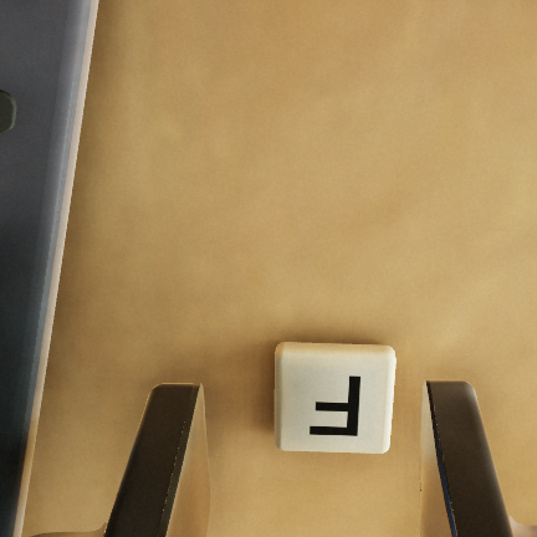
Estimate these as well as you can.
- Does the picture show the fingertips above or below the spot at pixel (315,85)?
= below
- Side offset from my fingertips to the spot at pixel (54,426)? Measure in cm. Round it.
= left: 4
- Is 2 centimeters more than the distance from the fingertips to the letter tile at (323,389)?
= yes
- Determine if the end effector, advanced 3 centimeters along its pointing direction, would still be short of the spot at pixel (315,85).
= no
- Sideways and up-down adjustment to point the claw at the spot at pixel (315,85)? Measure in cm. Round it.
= right: 0, up: 5
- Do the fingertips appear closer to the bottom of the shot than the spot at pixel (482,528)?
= no
